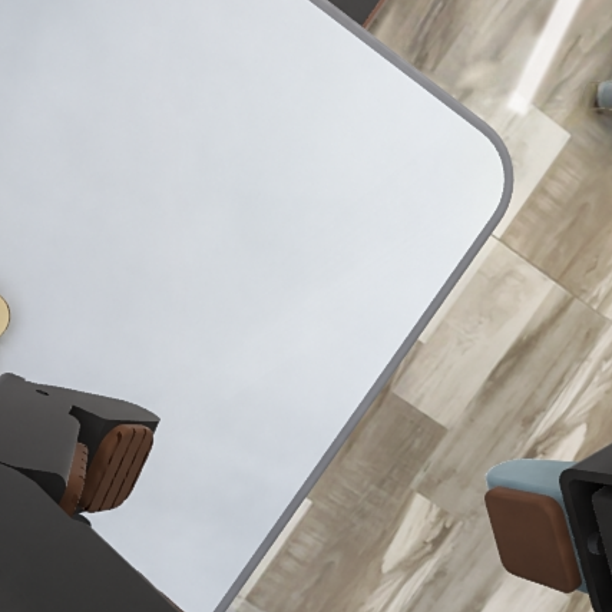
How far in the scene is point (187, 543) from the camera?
0.23 m

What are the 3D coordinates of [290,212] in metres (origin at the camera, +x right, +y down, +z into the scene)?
(-0.005, -0.031, 0.218)

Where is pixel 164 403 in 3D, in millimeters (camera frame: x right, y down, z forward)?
(-48, 33, 220)

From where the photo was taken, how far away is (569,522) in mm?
122

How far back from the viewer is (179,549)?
0.740ft

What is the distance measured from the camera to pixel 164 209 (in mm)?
213

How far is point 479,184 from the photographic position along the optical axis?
0.23 m

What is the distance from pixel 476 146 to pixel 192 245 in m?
0.10

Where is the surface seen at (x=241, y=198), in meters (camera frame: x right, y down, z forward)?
(-0.021, -0.036, 0.216)

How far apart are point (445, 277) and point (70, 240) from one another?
127 millimetres

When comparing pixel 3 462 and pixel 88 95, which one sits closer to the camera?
pixel 3 462

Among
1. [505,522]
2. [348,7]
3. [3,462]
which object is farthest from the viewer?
[348,7]

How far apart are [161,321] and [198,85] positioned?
3.08 inches

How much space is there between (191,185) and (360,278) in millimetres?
65

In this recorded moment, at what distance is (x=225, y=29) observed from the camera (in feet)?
0.69

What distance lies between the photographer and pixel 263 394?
0.22 meters

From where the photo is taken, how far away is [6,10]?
0.20 meters

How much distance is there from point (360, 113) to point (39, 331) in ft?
0.42

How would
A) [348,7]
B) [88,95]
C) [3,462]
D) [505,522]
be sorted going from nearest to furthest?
[3,462] → [505,522] → [88,95] → [348,7]

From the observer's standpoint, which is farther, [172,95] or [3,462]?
[172,95]

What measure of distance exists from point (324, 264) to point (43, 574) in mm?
172

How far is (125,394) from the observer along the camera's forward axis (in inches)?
8.58

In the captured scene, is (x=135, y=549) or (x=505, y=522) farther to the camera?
(x=135, y=549)
